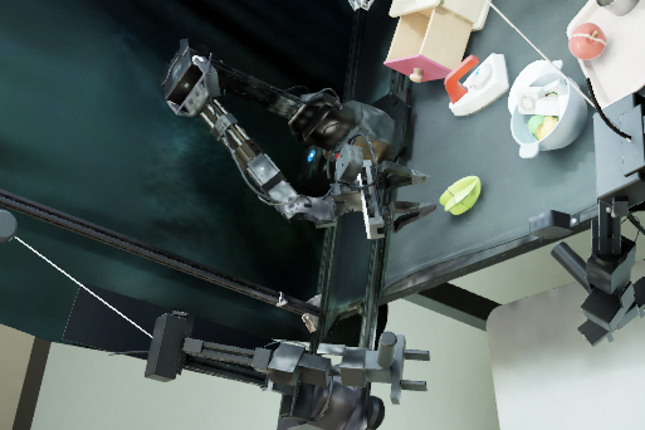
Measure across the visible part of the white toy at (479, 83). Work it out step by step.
Physical size ≈ 10.7 cm
Opposite edges: (446, 89), (509, 78)
Size in the image = √((509 - 446)² + (89 - 78)²) = 64 px
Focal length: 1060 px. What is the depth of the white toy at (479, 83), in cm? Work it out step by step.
Depth = focal length · physical size / size in the image = 1060 · 10.7 / 64 = 177.2 cm
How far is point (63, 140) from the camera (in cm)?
185.4
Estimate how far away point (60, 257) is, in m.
1.817
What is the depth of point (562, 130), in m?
1.541
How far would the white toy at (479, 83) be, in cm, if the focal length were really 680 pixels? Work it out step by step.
Depth = focal length · physical size / size in the image = 680 · 10.7 / 64 = 113.7 cm
